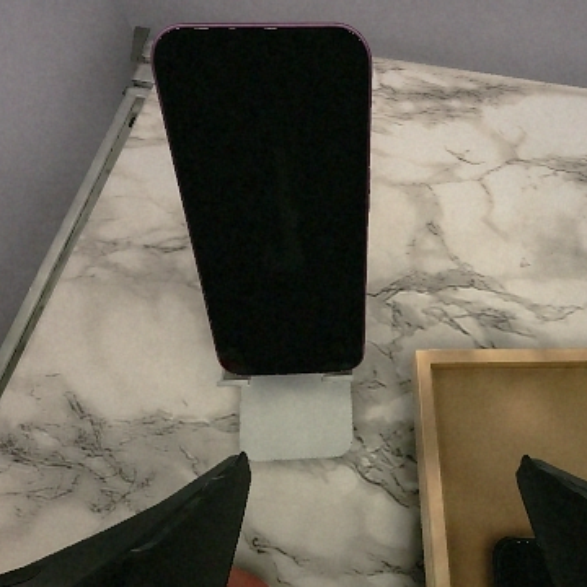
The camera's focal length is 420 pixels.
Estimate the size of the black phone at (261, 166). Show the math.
Actual span ~ 14.4 cm
Opposite edges: (261, 22), (261, 374)
Span in pixels = 374 - 22 = 352 px
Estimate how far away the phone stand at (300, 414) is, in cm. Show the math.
Actual span ~ 6.7 cm
Opposite edges: (240, 414), (351, 414)
Span in pixels = 351 - 240 = 111 px
Depth = focal length * actual span / span in pixels = 420 * 6.7 / 111 = 25.4 cm
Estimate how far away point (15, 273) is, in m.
0.315
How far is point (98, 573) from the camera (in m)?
0.060
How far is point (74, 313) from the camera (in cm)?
27.9
